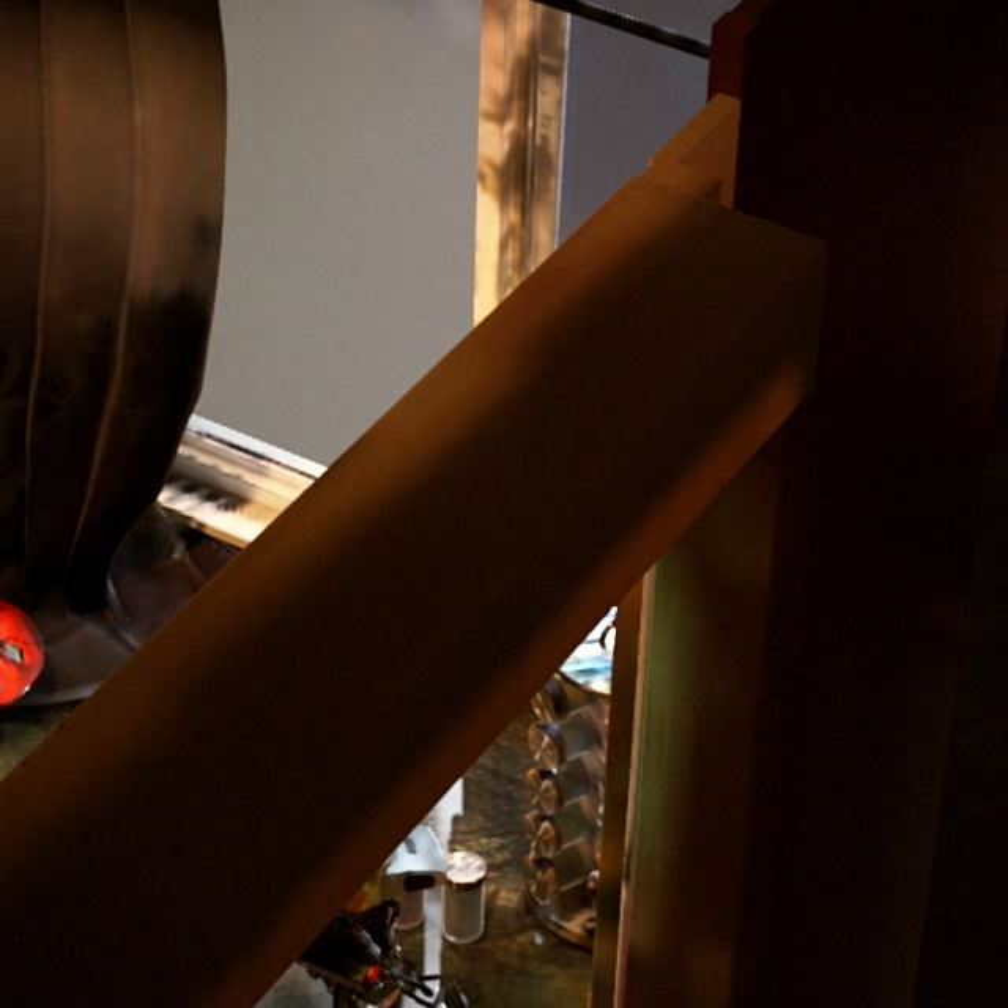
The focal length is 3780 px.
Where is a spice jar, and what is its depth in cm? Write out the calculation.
Pixel: (466, 915)
Endpoints: (441, 912), (483, 912)
Size in the image = 483 - 441 = 42 px
Real size ≈ 4.1 cm
Depth = focal length * real size / size in the image = 3780 * 4.1 / 42 = 369.0 cm
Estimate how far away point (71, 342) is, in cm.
391.0
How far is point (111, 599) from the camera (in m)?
4.032
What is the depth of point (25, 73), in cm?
379.5
